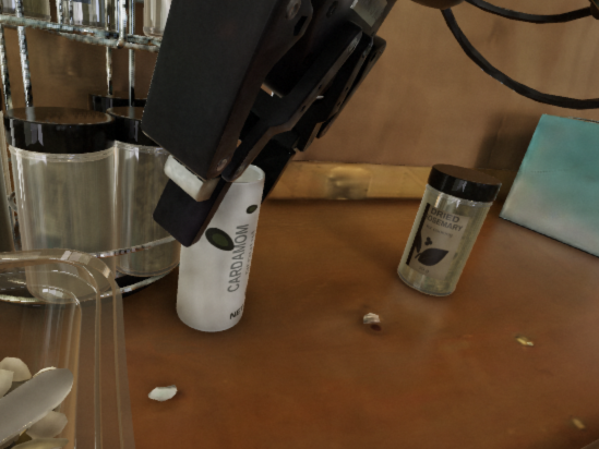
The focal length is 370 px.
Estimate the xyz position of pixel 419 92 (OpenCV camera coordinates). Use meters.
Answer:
(0.135, -0.153, 0.440)

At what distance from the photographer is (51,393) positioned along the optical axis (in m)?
0.110

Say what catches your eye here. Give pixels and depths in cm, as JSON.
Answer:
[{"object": "teal box", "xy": [582, 195], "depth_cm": 43.6}]

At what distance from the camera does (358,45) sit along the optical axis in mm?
145

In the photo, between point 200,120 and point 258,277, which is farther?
point 258,277

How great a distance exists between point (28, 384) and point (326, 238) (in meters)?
0.262

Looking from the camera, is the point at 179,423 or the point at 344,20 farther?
the point at 179,423

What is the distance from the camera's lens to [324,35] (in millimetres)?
118

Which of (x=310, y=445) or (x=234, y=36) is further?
(x=310, y=445)

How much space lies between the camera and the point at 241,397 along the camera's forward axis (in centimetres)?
17.3

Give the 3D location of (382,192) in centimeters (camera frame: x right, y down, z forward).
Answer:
(9.8, -4.0, 46.7)

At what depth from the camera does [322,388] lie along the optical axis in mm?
189

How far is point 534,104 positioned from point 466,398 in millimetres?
473

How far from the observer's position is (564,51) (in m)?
0.524

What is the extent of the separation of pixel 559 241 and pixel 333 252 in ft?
0.971

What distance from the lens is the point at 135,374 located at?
170 mm

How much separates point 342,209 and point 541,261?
199 millimetres

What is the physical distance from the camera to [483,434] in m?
0.188
